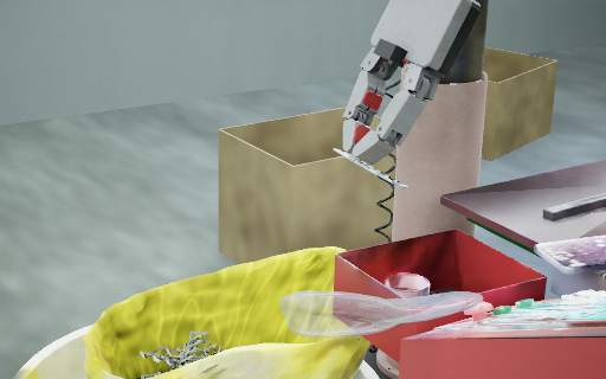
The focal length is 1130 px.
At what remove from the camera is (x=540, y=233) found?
1.47 m

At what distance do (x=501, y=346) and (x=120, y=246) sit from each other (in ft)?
7.68

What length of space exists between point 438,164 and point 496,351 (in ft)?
2.94

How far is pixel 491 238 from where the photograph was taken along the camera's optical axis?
138.64 inches

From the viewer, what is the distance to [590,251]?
1.39 metres

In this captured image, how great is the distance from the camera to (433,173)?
6.732ft

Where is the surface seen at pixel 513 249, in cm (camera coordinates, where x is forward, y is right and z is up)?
(344.6, 63.8, -18.2)

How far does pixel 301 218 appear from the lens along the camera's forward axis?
118.84 inches

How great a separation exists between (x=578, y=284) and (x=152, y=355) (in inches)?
27.57

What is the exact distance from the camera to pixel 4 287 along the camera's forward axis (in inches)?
122.24

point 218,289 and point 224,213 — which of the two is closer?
point 218,289

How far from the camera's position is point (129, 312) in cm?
182.2

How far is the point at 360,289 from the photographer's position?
1430 mm

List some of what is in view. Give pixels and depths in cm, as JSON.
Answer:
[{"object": "grey metal bar", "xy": [552, 216], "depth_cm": 150.9}, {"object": "white comb shaped runner", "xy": [367, 167], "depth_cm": 158.5}, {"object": "clear plastic bag", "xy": [302, 319], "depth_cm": 132.7}]

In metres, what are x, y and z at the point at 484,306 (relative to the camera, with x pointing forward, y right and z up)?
(1.306, 0.209, -0.134)

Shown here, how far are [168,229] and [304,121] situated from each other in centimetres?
54.8

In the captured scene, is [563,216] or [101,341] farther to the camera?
[101,341]
